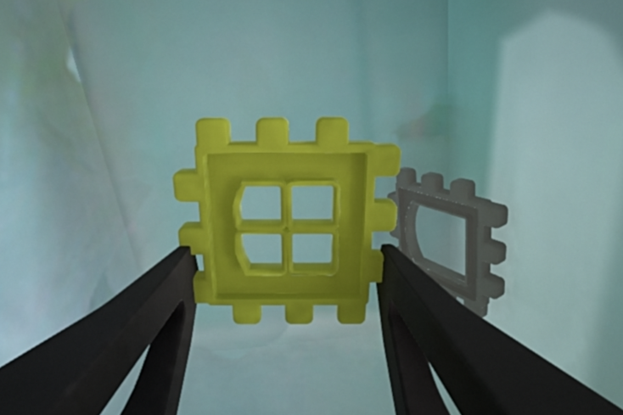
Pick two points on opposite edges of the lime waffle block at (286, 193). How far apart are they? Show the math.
Real size ~ 5.4 cm
Edge pixels: (286, 119), (286, 321)
Size in the image = 321 - 119 = 202 px
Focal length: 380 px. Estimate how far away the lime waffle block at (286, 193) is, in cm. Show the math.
Depth = focal length * real size / size in the image = 380 * 5.4 / 202 = 10.2 cm
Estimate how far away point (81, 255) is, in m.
0.154
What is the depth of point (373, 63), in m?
0.161
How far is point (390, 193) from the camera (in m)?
0.177
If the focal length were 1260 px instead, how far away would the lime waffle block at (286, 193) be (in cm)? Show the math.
Depth = focal length * real size / size in the image = 1260 * 5.4 / 202 = 33.7 cm
